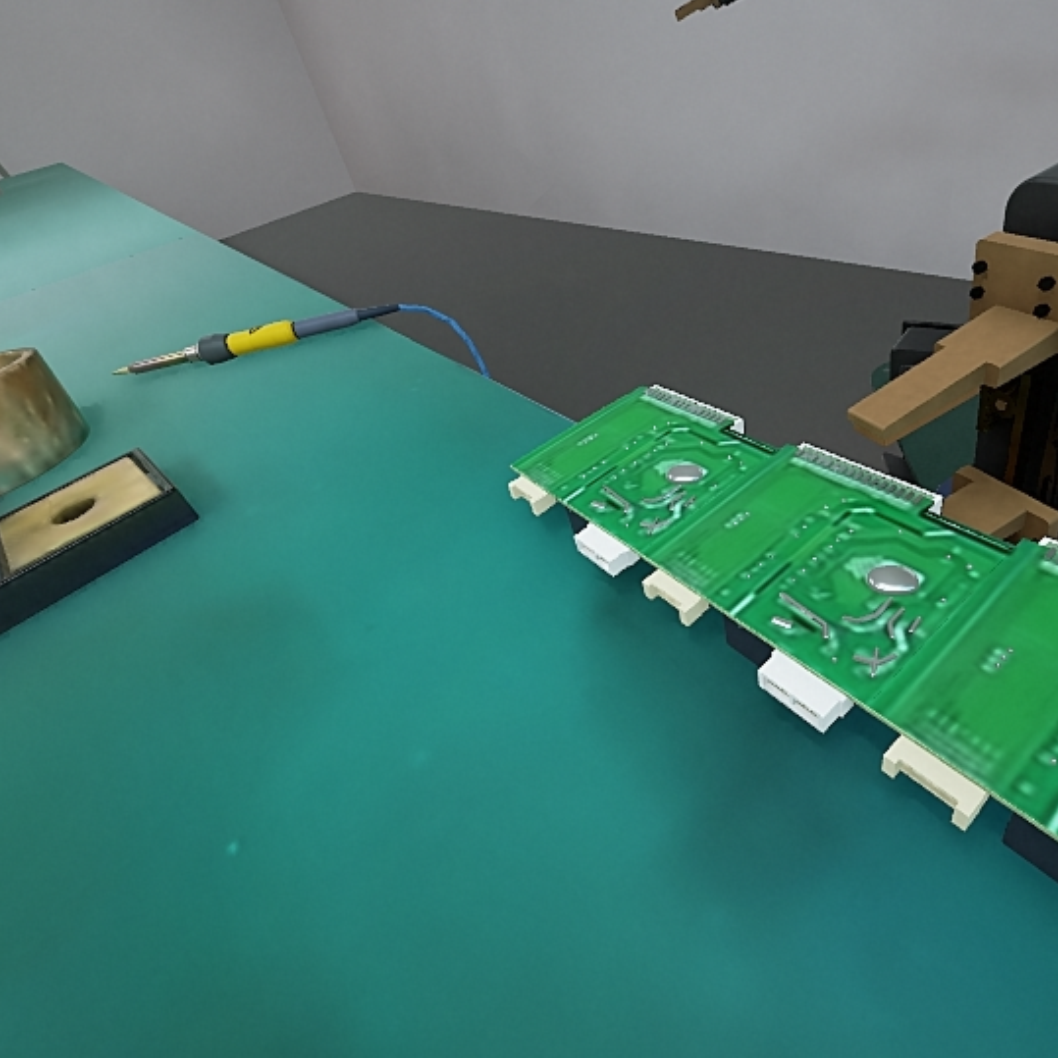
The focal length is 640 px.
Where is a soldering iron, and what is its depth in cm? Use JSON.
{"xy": [307, 326], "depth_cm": 42.6}
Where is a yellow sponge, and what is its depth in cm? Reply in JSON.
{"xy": [118, 483], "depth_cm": 28.5}
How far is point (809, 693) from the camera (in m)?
0.136
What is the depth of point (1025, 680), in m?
0.127
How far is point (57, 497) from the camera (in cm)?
28.6
